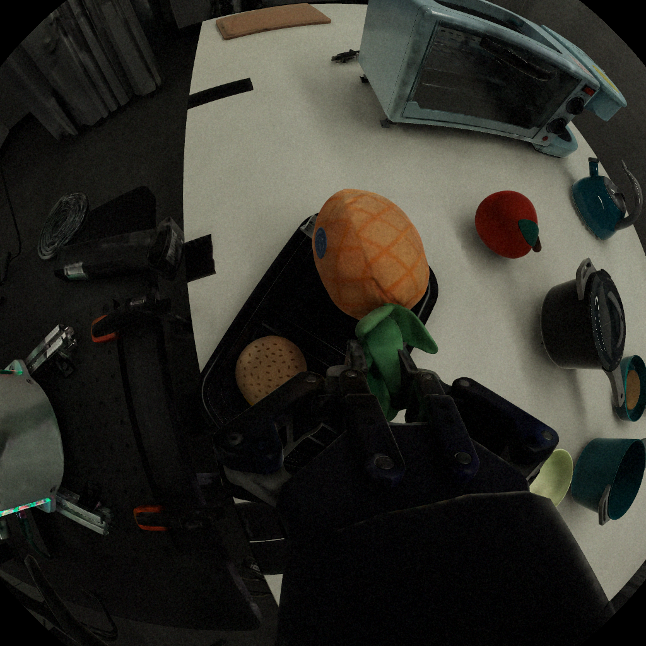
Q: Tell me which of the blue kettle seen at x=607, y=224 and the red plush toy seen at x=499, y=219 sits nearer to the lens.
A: red plush toy
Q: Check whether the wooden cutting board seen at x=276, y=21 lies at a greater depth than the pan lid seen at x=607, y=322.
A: yes
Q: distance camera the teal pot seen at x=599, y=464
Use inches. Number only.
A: 8.2
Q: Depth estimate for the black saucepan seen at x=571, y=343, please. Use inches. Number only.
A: 8.8
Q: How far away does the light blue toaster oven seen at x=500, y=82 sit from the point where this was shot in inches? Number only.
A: 8.4
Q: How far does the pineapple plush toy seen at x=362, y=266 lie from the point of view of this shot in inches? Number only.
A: 6.3
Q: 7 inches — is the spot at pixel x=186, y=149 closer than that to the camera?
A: no
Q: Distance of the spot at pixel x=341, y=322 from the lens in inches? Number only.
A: 11.0
